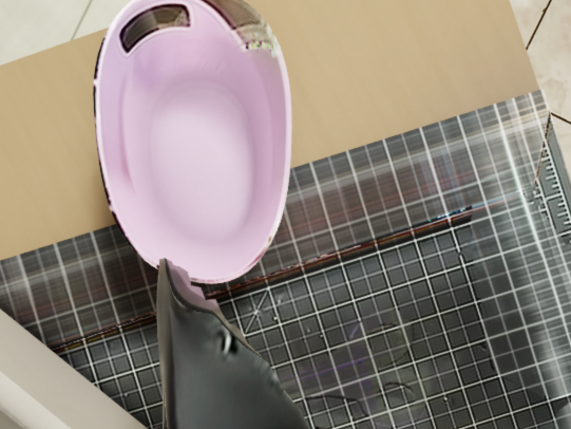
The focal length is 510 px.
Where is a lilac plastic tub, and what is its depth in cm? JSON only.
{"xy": [225, 189], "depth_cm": 32.9}
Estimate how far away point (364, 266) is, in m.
0.332
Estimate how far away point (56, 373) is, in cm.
30.3
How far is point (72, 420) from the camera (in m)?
0.275
